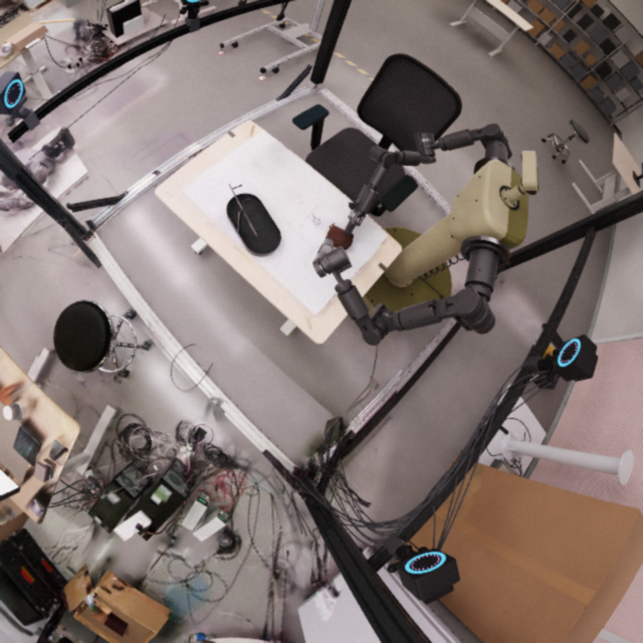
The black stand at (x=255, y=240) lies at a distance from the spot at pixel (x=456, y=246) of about 0.79 metres.
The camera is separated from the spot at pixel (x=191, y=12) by 0.90 metres.
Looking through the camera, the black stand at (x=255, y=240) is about 1.26 metres away.
